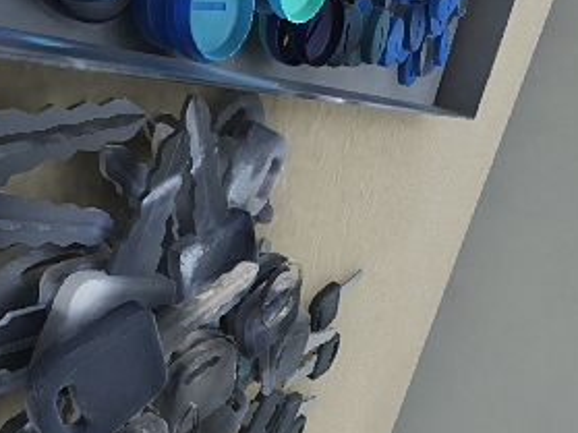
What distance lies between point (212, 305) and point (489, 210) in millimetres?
535

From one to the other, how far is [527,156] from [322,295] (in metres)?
0.429

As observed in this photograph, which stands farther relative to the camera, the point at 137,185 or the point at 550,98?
the point at 550,98

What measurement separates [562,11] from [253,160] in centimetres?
54.6

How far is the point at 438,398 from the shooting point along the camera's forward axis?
24.24 inches

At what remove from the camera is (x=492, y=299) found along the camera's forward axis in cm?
57.1

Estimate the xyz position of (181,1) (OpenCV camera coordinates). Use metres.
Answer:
(-0.018, -0.036, 0.079)

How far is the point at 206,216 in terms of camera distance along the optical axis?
104 millimetres

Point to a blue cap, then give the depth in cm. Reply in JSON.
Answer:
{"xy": [210, 36], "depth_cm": 9.0}

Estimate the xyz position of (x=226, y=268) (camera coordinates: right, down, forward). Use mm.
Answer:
(-15, 13, 112)

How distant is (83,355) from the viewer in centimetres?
7.8

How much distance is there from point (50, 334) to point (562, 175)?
0.572 metres

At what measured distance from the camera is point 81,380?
3.15 inches

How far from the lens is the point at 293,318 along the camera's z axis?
0.154m

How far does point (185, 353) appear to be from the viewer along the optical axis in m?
0.135

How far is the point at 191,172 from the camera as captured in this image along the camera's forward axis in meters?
0.097
